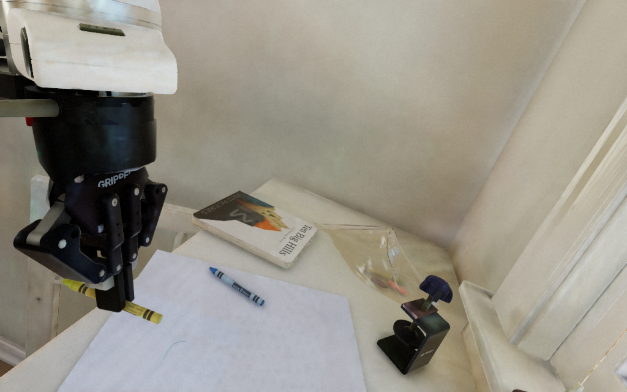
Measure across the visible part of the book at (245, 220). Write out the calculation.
True size ≈ 18.3 cm
Opposite edges: (211, 204), (303, 249)
Apparent size = √((303 − 211)² + (249 − 204)²) = 102 px
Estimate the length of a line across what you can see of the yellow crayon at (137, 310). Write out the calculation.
True size ≈ 3.2 cm
Opposite edges: (125, 305), (161, 320)
Apparent size = √((161 − 125)² + (320 − 305)²) = 39 px
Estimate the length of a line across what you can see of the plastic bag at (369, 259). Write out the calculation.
True size ≈ 9.4 cm
Opposite edges: (354, 273), (397, 237)
Apparent size = √((397 − 354)² + (273 − 237)²) = 56 px
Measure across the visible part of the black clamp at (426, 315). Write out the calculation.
True size ≈ 12.3 cm
Opposite edges: (394, 365), (448, 283)
Apparent size = √((448 − 394)² + (365 − 283)²) = 98 px
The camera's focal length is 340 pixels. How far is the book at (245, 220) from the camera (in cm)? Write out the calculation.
Depth = focal length × true size ÷ apparent size = 340 × 18.3 ÷ 102 = 61.0 cm
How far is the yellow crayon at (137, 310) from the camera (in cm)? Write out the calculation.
Depth = focal length × true size ÷ apparent size = 340 × 3.2 ÷ 39 = 27.9 cm
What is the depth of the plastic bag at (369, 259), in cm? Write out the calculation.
Depth = focal length × true size ÷ apparent size = 340 × 9.4 ÷ 56 = 57.1 cm
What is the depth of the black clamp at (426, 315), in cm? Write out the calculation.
Depth = focal length × true size ÷ apparent size = 340 × 12.3 ÷ 98 = 42.7 cm
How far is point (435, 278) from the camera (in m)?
0.410
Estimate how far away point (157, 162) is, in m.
0.952
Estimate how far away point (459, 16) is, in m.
0.697
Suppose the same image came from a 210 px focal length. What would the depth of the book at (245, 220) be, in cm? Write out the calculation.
Depth = focal length × true size ÷ apparent size = 210 × 18.3 ÷ 102 = 37.7 cm
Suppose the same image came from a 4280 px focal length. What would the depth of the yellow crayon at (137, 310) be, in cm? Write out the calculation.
Depth = focal length × true size ÷ apparent size = 4280 × 3.2 ÷ 39 = 351.2 cm
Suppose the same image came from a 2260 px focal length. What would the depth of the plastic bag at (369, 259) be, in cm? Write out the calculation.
Depth = focal length × true size ÷ apparent size = 2260 × 9.4 ÷ 56 = 379.4 cm
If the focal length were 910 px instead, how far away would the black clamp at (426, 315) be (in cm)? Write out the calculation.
Depth = focal length × true size ÷ apparent size = 910 × 12.3 ÷ 98 = 114.2 cm
